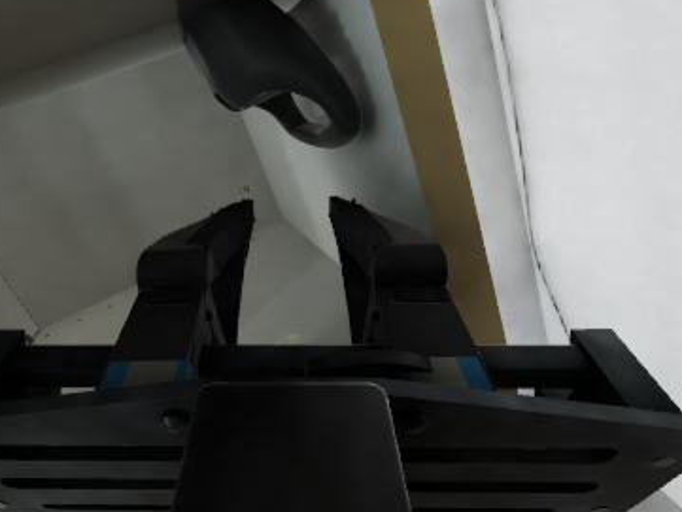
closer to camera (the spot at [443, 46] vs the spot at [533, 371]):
the spot at [533, 371]
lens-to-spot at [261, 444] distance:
0.048 m
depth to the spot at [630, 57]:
0.377 m
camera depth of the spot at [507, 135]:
0.543 m
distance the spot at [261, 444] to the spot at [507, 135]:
0.584 m
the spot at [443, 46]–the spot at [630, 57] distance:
0.184 m
